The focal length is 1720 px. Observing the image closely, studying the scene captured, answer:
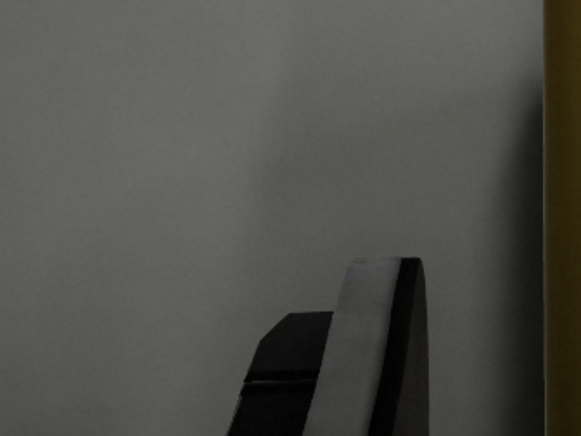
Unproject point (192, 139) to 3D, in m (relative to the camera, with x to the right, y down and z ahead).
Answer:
(-0.013, -0.010, 0.228)

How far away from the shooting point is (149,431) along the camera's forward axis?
0.222m

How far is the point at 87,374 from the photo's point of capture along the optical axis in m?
0.225

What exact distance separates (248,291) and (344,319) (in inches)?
3.29

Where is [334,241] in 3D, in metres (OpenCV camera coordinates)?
(0.006, 0.003, 0.223)

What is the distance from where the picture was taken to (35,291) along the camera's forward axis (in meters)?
0.227

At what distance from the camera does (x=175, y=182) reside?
227 millimetres

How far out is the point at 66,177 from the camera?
0.752 ft

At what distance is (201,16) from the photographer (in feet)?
0.756

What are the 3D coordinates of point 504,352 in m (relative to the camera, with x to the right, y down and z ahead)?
(0.027, 0.017, 0.218)

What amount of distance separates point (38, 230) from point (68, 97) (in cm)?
1.8

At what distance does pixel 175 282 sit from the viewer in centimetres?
22.5

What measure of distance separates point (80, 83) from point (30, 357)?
0.036 metres

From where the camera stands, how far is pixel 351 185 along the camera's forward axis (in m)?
0.224

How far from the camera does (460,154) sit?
0.223 meters
